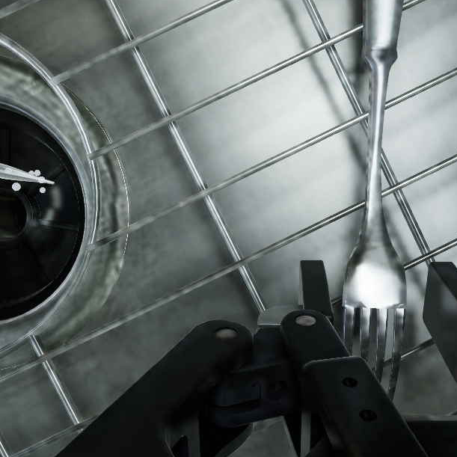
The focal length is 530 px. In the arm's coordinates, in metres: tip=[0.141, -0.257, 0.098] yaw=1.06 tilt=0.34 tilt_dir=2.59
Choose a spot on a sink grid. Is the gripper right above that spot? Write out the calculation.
Sink grid: pixel (326, 39)
Going straight down, the gripper lands at: (367, 284)
Offset right in the picture ≈ -0.015 m
Offset up in the picture ≈ 0.082 m
Picture right, in the arm's axes = (cos(yaw), sin(yaw)) = (cos(1.06), sin(1.06)) = (0.489, 0.872)
Picture up, in the arm's axes = (-sin(yaw), cos(yaw)) = (-0.872, 0.489)
Move = offset right · picture right + offset up · picture up = -0.015 · (0.489, 0.872) + 0.082 · (-0.872, 0.489) = (-0.079, 0.027) m
Goal = tip + move = (0.141, -0.257) + (-0.079, 0.027) = (0.062, -0.230) m
Distance to move = √((-0.079)² + 0.027²) = 0.083 m
Lined up (within 0.02 m)? 0.083 ≥ 0.02, so no
